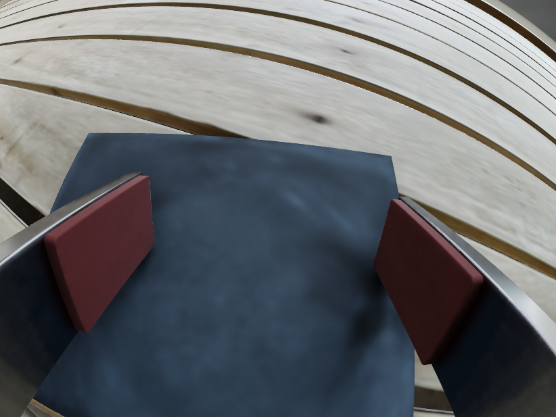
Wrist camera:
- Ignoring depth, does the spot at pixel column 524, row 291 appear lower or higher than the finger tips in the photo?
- Lower.
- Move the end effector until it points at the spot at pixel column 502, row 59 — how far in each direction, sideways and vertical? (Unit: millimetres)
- Right 284 mm / up 127 mm.
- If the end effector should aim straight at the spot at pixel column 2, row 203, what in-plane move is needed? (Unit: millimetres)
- Left 132 mm / up 1 mm.
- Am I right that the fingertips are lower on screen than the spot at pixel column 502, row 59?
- Yes.
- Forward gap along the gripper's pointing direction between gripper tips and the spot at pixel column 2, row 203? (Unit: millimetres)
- About 8 mm.
